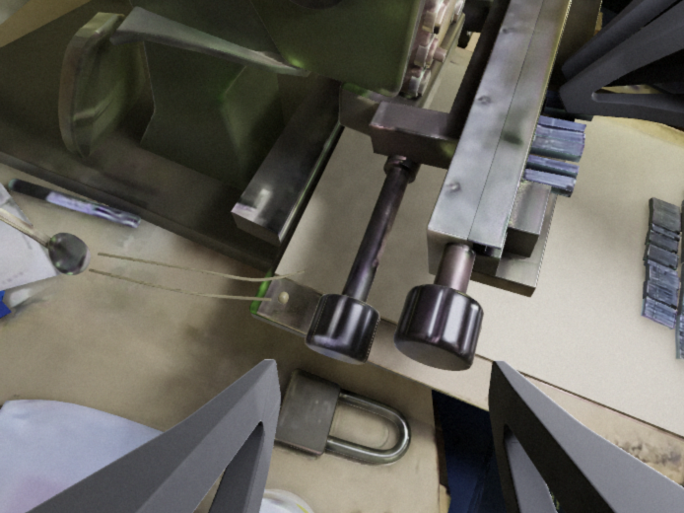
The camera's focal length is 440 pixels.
- lateral correction for the metal padlock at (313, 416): 2.4 in to the left
- required vertical fingertip shift to the point at (365, 110), wrist frame: 1.5 in up
- the metal type block at (660, 209) horizontal offset from tool tip: 8.9 in to the right
- fingertip plane to the metal padlock: 7.3 in
- the point at (561, 155) distance from fingertips: 6.2 in
